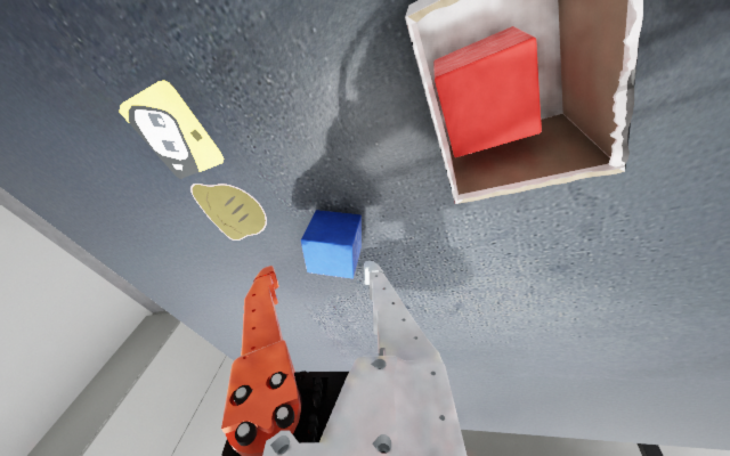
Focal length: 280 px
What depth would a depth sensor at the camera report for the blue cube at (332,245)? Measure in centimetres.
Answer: Estimated at 15.6 centimeters.
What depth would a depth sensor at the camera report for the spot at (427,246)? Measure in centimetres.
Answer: Estimated at 18.4 centimeters.
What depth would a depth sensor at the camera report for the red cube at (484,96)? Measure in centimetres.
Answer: Estimated at 9.3 centimeters.
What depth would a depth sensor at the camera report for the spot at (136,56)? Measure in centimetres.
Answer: Estimated at 13.6 centimeters.
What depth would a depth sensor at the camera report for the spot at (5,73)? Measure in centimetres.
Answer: Estimated at 15.4 centimeters.
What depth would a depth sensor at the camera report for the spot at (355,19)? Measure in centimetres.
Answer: Estimated at 11.1 centimeters.
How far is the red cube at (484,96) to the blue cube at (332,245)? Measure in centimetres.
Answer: 10.1 centimeters
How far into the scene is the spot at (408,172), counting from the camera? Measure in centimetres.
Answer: Its depth is about 15.1 centimeters.
